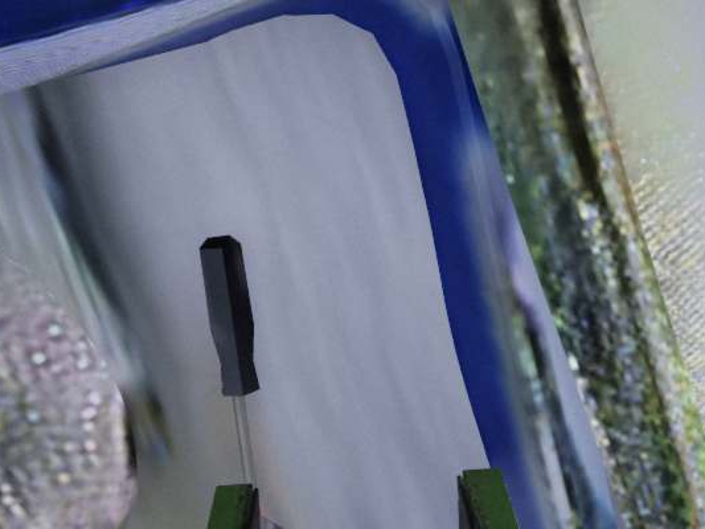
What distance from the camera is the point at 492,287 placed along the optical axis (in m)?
0.18

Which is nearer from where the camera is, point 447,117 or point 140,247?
point 447,117

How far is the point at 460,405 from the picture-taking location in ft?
0.72

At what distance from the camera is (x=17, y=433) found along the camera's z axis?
22.6cm

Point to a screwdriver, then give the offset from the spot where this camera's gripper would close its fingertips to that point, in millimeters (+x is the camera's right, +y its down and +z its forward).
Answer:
[229,345], offset (-41, -26, 92)

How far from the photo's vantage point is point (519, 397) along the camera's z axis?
0.18 metres

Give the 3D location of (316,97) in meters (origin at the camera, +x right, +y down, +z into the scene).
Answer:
(-0.010, -0.047, 0.216)

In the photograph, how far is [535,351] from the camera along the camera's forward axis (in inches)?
6.92

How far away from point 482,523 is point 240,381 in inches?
5.13

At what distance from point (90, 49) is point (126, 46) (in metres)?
0.02

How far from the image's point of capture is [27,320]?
22.4 cm

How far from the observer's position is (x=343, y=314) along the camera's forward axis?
245 mm

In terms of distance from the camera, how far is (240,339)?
0.813 ft

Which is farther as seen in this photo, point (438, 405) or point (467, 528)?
point (438, 405)

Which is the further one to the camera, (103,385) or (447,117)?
(103,385)

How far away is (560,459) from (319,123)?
0.11 meters

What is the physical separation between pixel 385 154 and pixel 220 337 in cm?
8.6

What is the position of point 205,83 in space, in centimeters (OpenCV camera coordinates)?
(-4.6, -5.7, 24.3)
